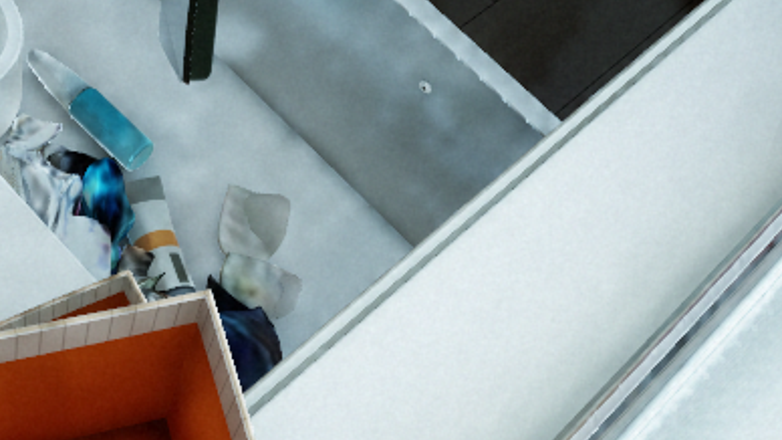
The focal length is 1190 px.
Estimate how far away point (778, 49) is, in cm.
49.7
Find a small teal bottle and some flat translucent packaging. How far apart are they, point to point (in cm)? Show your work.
Small teal bottle: at (83, 107), depth ~ 84.5 cm
Flat translucent packaging: at (258, 221), depth ~ 85.8 cm
Gap across the image ~ 14.7 cm
Depth gap = 85.8 - 84.5 = 1.3 cm
Distance = sqrt(gap across the image**2 + depth gap**2) = sqrt(14.7**2 + 1.3**2) = 14.8 cm
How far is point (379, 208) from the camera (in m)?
0.879
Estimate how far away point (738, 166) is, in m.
0.461
